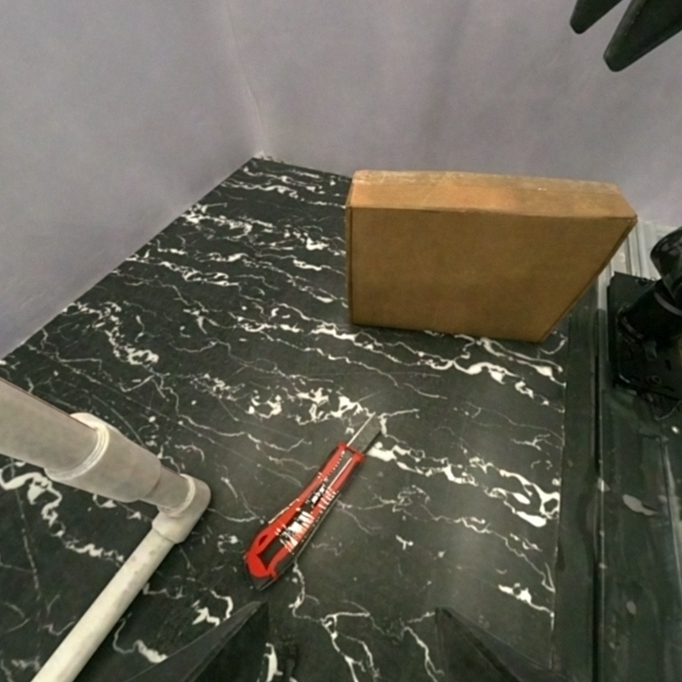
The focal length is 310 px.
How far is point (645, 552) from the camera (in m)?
0.288
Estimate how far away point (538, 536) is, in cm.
29.6
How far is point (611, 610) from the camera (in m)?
0.266
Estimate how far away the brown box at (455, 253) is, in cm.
31.4
